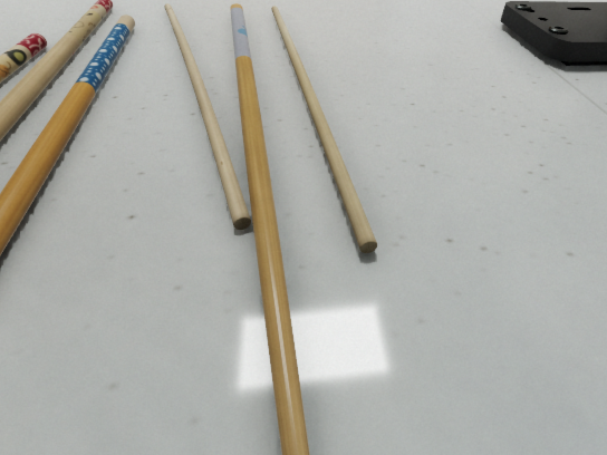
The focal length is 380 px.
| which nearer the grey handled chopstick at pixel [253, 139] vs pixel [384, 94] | The grey handled chopstick at pixel [253, 139] |
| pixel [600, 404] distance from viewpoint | 0.07 m |
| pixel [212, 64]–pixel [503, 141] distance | 0.13 m |
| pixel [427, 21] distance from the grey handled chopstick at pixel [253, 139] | 0.17 m |
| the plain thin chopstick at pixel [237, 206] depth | 0.11 m |
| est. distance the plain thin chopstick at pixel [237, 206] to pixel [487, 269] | 0.07 m |
